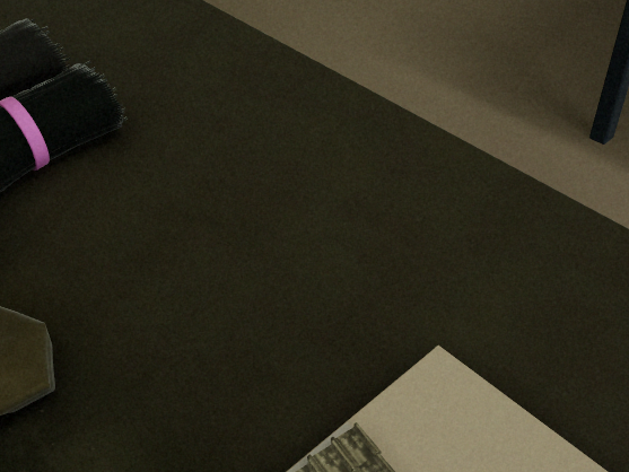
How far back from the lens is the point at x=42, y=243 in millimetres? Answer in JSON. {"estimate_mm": 457}
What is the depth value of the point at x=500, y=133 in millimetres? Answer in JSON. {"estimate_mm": 1817}
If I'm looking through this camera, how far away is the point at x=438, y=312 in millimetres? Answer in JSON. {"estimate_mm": 405}
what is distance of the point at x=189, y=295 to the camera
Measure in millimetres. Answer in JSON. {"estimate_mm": 421}
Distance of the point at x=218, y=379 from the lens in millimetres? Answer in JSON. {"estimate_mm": 379}
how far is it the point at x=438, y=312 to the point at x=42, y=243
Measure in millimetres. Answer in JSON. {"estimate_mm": 242}
